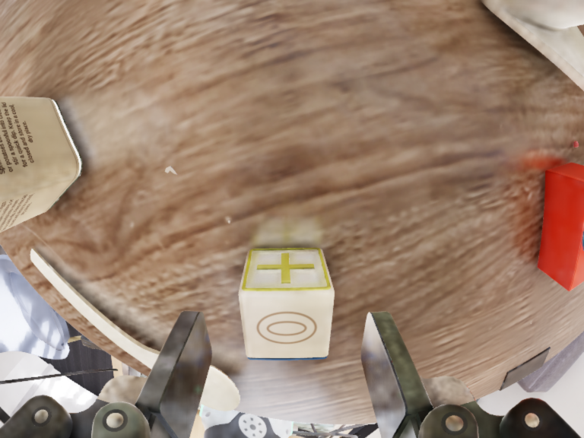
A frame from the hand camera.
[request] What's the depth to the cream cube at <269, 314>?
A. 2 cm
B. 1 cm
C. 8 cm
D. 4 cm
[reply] C
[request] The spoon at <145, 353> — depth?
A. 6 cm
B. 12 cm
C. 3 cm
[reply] B
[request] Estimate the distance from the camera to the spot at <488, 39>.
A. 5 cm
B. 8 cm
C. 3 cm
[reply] B
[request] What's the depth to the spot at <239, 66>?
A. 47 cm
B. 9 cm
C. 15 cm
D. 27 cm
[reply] B
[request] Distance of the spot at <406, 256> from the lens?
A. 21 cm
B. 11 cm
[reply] B
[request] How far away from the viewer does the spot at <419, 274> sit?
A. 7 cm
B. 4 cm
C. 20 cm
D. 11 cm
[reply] D
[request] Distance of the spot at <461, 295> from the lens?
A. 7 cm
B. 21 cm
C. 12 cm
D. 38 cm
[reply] C
